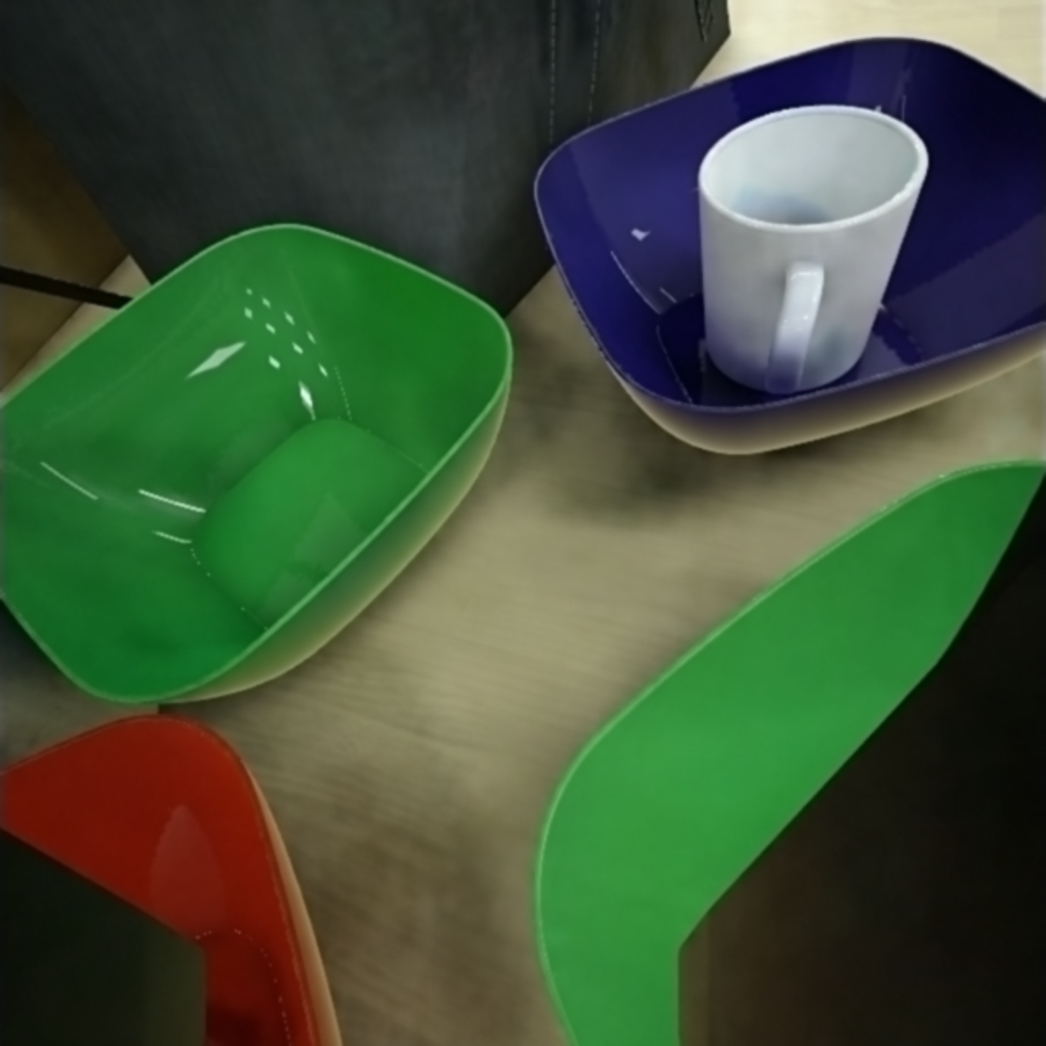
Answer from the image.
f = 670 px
If you measured from the camera, would the green bowl near <326, 440> or the white cup be closer?
Answer: white cup
will need to grip the white cup, how wide is it
Report lengths in metres. Leave out the unit.
Answer: 0.077
